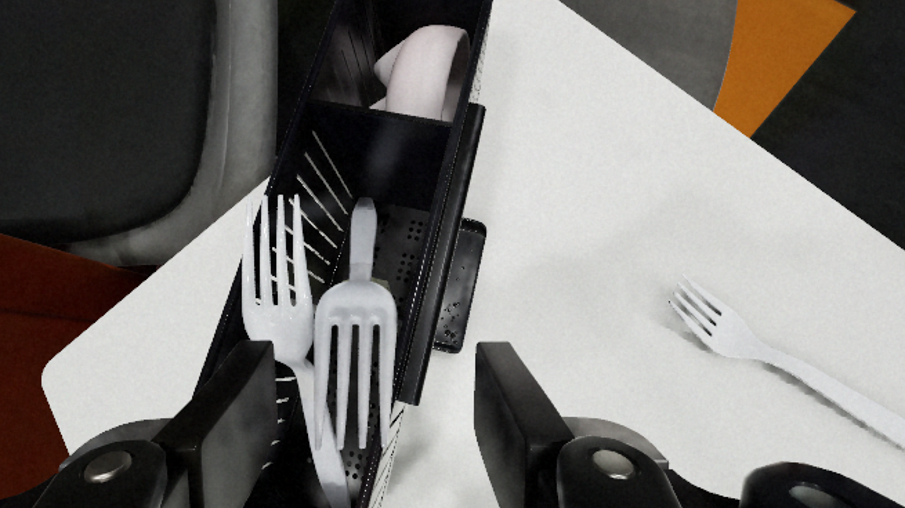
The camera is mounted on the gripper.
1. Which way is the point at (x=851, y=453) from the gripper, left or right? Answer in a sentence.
Relative to the end effector, the point at (x=851, y=453) falls on the right.
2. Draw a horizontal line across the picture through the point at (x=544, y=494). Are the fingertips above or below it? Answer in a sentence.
The fingertips appear above the point at (x=544, y=494) in the picture.
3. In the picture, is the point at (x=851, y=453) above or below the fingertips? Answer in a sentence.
The point at (x=851, y=453) appears below the fingertips in the picture.
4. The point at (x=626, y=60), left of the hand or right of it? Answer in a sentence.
The lateral correction needed for the point at (x=626, y=60) is to the right.
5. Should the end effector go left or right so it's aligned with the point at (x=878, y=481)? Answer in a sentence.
Relative to my fingers, the point at (x=878, y=481) is on my right.
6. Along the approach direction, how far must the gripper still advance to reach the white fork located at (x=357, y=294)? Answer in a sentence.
The approach-axis offset between the TCP and the white fork located at (x=357, y=294) is 41 millimetres.
